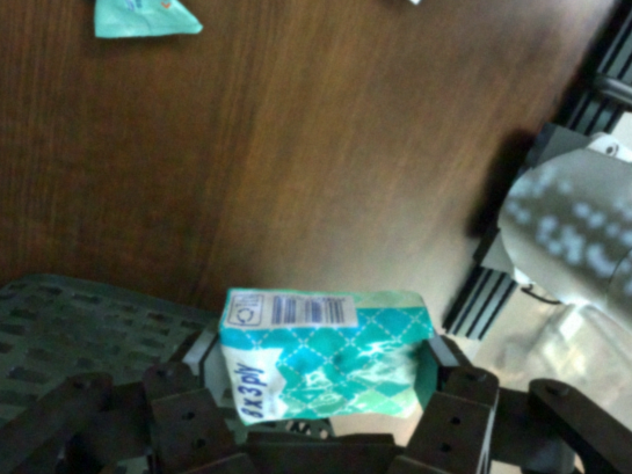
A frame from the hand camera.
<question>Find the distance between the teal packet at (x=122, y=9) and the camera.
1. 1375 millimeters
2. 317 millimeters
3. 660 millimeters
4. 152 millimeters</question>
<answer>2. 317 millimeters</answer>
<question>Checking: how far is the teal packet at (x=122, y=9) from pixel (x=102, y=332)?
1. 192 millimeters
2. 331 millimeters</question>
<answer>2. 331 millimeters</answer>
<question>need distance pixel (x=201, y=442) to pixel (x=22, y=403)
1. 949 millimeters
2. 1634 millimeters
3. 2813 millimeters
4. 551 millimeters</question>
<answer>4. 551 millimeters</answer>
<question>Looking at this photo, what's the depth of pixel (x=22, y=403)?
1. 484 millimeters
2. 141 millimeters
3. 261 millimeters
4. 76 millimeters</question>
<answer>1. 484 millimeters</answer>
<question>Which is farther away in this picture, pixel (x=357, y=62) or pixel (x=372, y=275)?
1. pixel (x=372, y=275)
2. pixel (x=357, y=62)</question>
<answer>1. pixel (x=372, y=275)</answer>
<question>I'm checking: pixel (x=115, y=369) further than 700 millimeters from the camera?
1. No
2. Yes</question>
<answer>1. No</answer>
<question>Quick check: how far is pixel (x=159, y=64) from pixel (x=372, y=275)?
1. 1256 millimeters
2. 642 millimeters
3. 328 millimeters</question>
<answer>3. 328 millimeters</answer>
